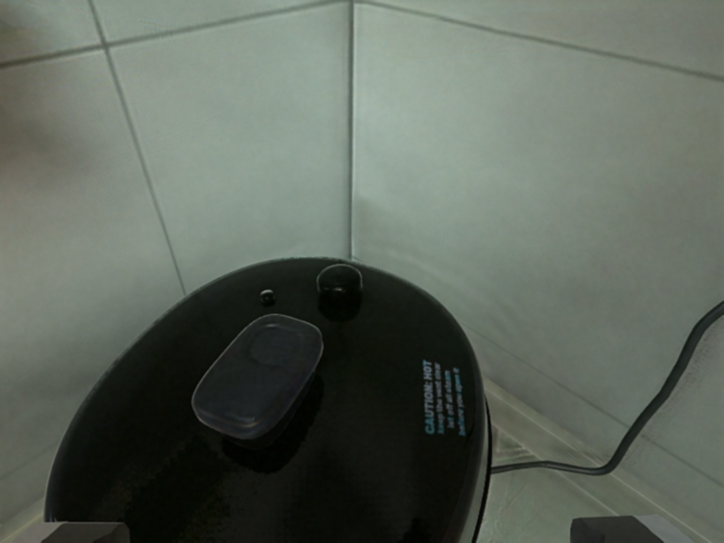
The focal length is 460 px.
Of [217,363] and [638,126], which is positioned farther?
[638,126]

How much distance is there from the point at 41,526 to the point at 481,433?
0.247m

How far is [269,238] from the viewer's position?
0.488 m

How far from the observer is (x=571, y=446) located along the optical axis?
18.84 inches

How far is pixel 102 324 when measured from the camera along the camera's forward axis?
0.389 m

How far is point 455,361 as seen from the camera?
0.313 m

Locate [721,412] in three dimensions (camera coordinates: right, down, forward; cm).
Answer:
(28.3, 11.1, 36.1)

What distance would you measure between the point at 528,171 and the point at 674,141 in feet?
0.344

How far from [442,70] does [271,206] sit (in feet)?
0.682

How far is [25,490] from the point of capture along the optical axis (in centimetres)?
41.1

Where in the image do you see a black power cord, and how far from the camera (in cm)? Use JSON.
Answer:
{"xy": [690, 345], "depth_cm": 30.3}

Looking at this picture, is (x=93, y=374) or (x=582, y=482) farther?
(x=582, y=482)

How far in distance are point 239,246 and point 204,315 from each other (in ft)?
0.440

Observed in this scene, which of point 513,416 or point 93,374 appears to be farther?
point 513,416

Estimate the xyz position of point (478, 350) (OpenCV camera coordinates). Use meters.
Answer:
(0.134, 0.091, 0.529)

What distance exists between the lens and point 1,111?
0.272 metres

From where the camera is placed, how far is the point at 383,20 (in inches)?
16.16

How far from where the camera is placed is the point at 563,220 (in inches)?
14.92
